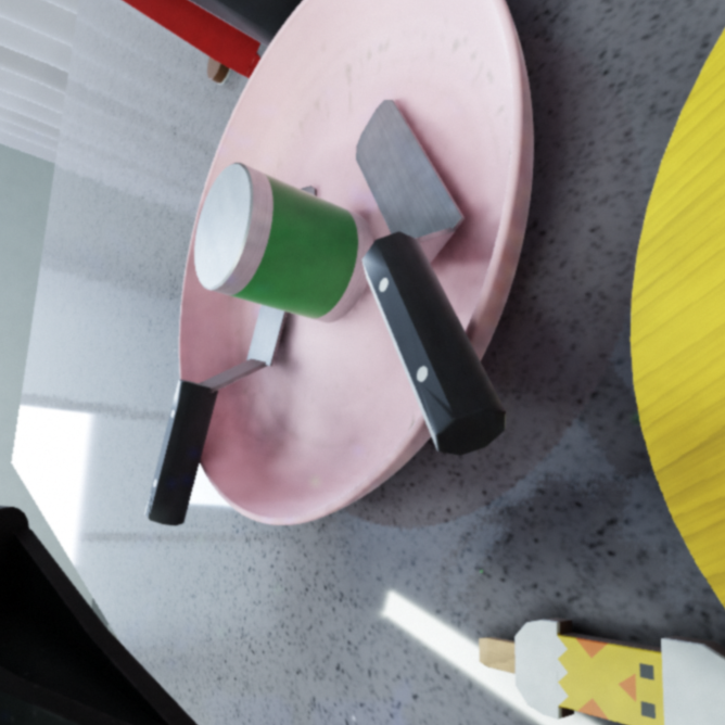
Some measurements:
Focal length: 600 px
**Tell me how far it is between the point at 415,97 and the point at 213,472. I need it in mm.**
185 mm

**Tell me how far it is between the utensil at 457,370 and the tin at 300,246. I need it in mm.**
106 mm

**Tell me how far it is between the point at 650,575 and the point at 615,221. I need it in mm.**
100 mm

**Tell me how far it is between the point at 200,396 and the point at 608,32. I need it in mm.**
206 mm

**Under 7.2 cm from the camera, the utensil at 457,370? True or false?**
false

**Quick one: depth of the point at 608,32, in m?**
0.201 m

